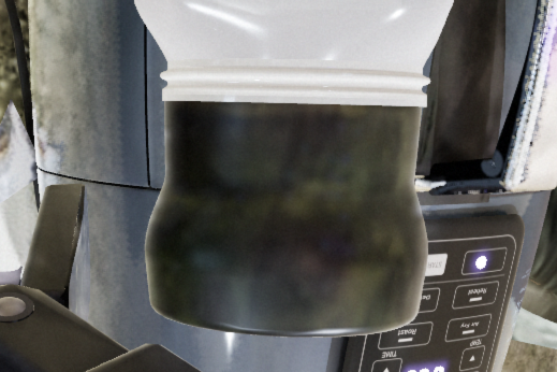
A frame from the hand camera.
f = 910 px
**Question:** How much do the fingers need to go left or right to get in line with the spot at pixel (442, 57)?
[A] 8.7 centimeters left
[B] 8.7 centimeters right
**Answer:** [B]

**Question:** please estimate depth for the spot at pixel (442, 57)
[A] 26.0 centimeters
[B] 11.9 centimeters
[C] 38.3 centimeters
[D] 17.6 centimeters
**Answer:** [C]

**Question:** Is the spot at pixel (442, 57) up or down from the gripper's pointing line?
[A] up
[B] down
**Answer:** [B]

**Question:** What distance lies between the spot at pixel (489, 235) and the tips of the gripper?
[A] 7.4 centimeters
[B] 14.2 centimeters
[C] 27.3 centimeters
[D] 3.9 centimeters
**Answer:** [C]

